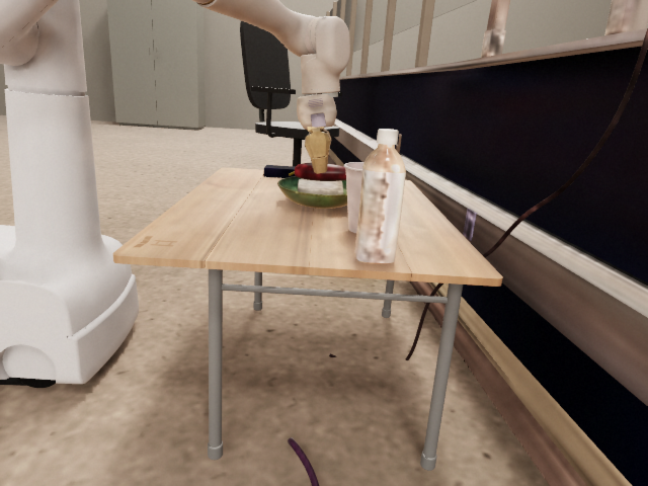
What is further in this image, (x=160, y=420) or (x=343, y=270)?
(x=160, y=420)

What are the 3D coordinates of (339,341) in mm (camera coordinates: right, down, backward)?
(47, 295, -1357)

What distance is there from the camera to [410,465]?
3.027 ft

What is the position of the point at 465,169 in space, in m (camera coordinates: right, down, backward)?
(0.491, -0.255, -1.581)

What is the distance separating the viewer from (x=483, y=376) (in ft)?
4.038

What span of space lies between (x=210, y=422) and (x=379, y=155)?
60.3 centimetres

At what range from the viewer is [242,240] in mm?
792

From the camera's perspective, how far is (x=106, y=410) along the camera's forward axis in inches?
39.93

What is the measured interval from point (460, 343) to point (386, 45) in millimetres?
1898

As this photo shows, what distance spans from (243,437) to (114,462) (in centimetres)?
24.9

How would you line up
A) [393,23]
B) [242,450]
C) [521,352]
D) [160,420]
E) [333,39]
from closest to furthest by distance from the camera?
[333,39]
[242,450]
[160,420]
[521,352]
[393,23]

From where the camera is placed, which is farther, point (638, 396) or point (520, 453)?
point (520, 453)

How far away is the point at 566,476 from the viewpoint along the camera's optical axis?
917mm

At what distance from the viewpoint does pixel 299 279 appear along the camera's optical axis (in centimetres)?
177.1

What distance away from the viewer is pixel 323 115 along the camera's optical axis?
93.9cm

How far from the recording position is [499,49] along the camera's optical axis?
52.77 inches

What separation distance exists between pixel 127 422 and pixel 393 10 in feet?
8.053
